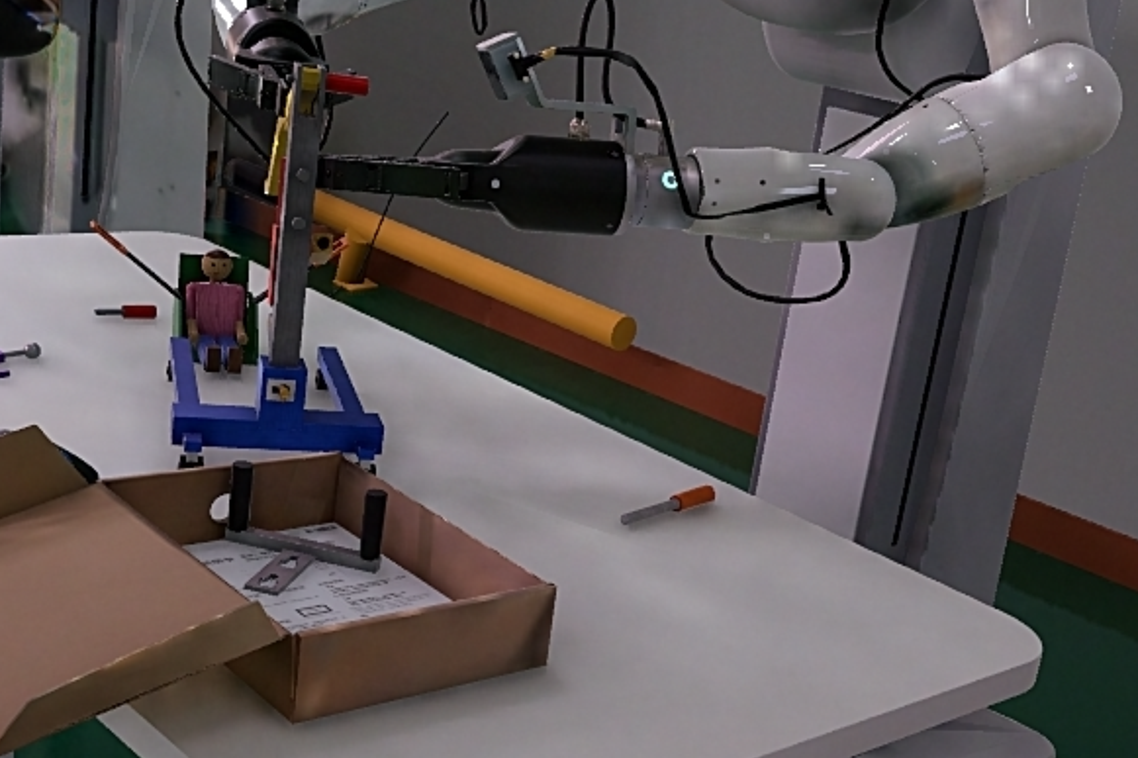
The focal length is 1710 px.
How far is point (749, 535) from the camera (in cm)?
128.3
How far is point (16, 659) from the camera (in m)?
0.883
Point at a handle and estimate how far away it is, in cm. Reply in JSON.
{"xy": [371, 541], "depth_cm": 109.6}
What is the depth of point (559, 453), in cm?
140.4
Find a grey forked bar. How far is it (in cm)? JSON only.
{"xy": [298, 169], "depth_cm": 119.4}
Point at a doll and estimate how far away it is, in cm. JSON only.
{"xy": [216, 306], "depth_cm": 152.4}
